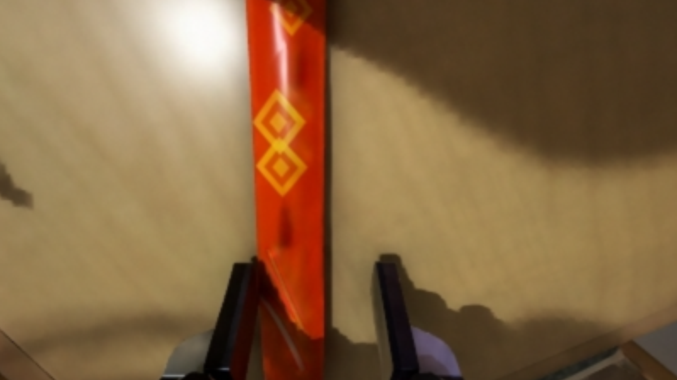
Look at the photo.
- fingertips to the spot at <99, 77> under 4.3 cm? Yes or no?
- no
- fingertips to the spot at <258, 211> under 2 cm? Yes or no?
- no
